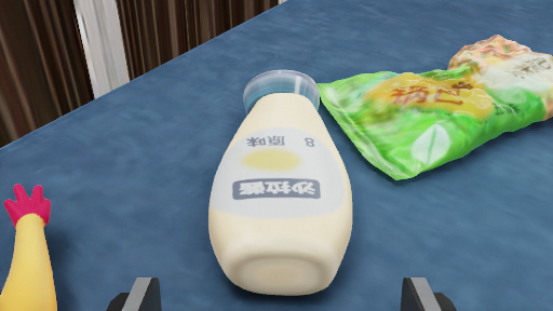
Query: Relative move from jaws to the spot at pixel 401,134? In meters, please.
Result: Right: 0.08 m, up: 0.01 m, forward: 0.16 m
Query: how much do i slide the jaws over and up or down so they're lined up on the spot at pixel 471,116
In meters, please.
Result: Right: 0.12 m, up: 0.02 m
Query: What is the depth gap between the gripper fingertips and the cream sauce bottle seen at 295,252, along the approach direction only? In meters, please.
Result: Approx. 0.04 m
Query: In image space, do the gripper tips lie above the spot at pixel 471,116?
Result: No
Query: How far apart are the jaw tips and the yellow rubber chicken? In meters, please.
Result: Approx. 0.13 m
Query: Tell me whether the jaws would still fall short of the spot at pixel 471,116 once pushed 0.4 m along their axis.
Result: No
